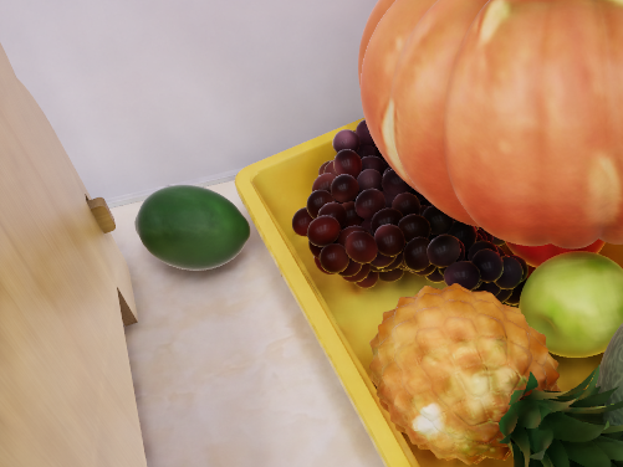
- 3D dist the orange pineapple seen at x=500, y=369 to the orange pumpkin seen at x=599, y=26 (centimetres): 18
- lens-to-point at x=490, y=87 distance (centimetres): 43
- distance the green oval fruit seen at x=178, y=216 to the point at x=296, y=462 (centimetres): 19
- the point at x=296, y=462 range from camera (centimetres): 54
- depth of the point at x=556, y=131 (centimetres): 42
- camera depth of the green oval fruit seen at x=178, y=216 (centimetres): 62
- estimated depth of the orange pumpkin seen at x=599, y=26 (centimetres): 42
